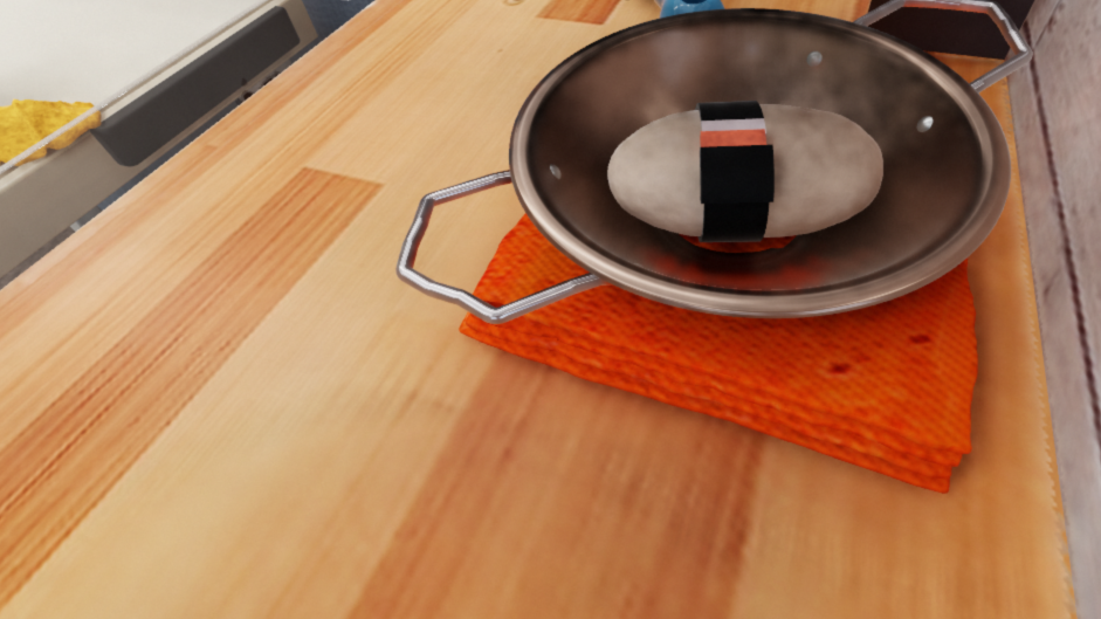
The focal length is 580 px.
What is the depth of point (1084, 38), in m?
0.144
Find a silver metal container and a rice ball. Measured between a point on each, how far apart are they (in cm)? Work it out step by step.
Silver metal container: pixel (556, 179), depth ≈ 13.1 cm
Rice ball: pixel (729, 169), depth ≈ 11.6 cm
Difference in the image plane ≈ 3.6 cm
Depth difference = 13.1 - 11.6 = 1.5 cm
Straight-line distance = √(difference in the image plane² + depth difference²) = √(3.6² + 1.5²) = 3.9 cm
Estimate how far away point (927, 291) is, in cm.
12.5
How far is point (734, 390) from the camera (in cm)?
11.6
